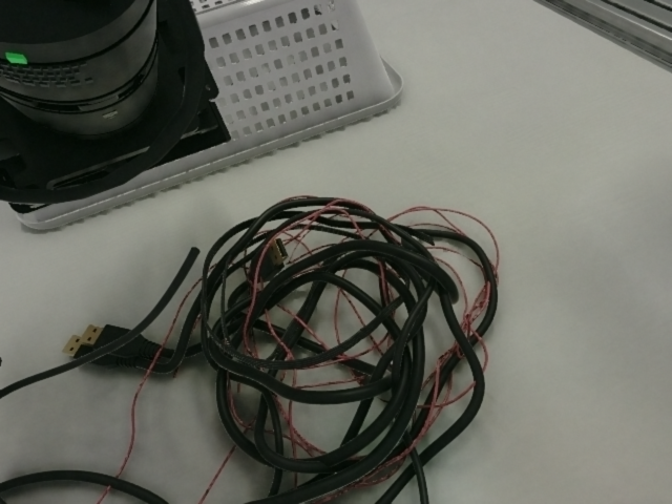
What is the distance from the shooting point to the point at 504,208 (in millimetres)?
290

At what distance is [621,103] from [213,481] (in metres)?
0.394

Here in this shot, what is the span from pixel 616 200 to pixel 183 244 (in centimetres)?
30.4

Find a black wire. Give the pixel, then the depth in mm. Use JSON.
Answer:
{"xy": [150, 319], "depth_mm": 182}

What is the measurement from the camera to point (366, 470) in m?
0.177

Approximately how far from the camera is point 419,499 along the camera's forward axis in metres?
0.192

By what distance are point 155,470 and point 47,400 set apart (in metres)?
0.089

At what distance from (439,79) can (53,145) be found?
334 mm

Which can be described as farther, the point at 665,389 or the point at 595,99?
the point at 595,99

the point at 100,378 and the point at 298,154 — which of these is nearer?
the point at 100,378

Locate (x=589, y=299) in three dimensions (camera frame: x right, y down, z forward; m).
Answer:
(0.144, 0.027, 0.239)

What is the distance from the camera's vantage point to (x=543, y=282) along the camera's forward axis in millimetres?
250

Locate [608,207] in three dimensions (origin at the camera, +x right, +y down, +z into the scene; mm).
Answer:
(179, -29, 277)

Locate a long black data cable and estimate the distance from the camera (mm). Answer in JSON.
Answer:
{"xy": [452, 321], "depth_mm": 195}

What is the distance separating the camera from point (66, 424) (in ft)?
0.786

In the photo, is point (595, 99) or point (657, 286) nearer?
point (657, 286)

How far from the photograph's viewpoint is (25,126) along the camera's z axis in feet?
0.550

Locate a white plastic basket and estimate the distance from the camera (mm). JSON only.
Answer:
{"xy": [386, 89], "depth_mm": 381}

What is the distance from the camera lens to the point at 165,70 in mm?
186

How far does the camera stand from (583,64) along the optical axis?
14.94 inches
